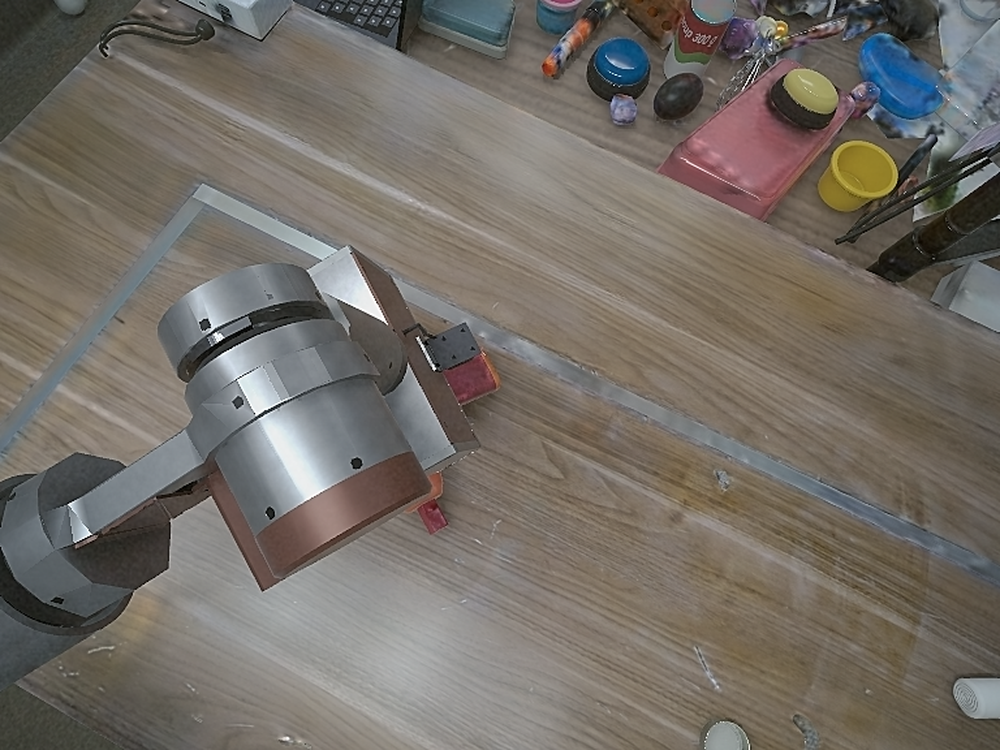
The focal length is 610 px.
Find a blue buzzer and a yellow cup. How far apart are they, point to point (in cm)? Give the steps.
Blue buzzer: at (632, 64), depth ~ 79.9 cm
Yellow cup: at (870, 180), depth ~ 80.4 cm
Gap across the image ~ 35.1 cm
Depth gap = 80.4 - 79.9 = 0.5 cm
Straight-line distance = sqrt(gap across the image**2 + depth gap**2) = sqrt(35.1**2 + 0.5**2) = 35.1 cm
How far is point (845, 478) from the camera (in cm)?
60.5
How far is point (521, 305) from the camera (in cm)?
63.6
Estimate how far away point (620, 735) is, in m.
0.521
